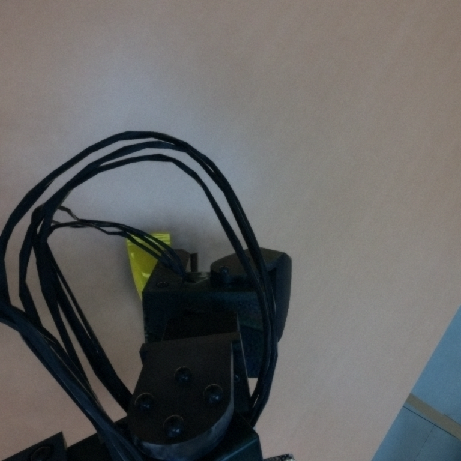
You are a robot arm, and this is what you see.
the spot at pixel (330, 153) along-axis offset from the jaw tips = 41 mm.
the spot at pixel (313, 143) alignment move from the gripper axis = 44 mm to the right, 52 mm up.
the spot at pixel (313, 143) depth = 198 mm.
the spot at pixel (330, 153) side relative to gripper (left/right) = Right.
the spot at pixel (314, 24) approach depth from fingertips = 36 mm.
